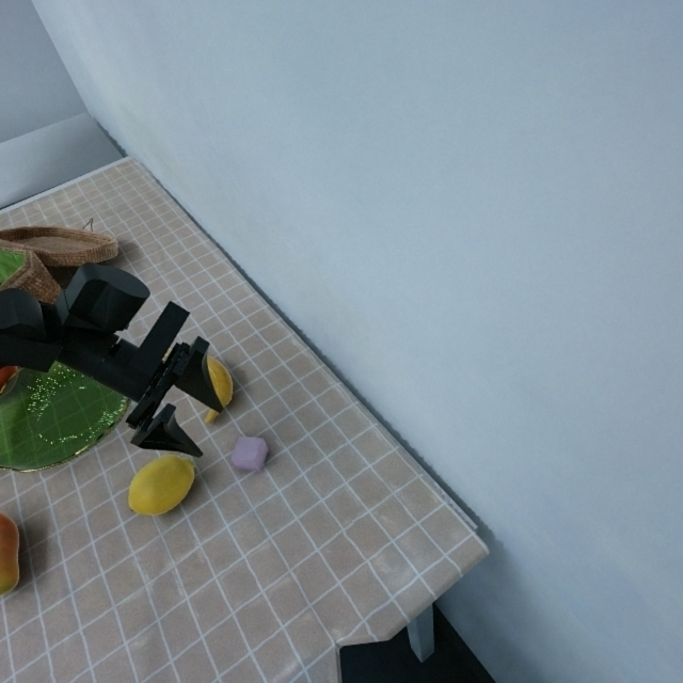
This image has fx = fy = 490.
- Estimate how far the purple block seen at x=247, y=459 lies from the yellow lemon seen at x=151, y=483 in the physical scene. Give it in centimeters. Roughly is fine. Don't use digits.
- Twelve centimetres
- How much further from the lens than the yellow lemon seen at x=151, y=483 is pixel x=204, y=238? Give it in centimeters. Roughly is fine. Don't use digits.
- Forty-seven centimetres
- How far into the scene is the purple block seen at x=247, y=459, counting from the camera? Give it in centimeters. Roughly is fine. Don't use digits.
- Sixty-five centimetres
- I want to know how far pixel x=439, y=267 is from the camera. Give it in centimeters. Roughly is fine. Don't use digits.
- Thirty-nine centimetres
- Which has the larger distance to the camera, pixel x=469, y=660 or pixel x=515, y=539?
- Pixel x=469, y=660
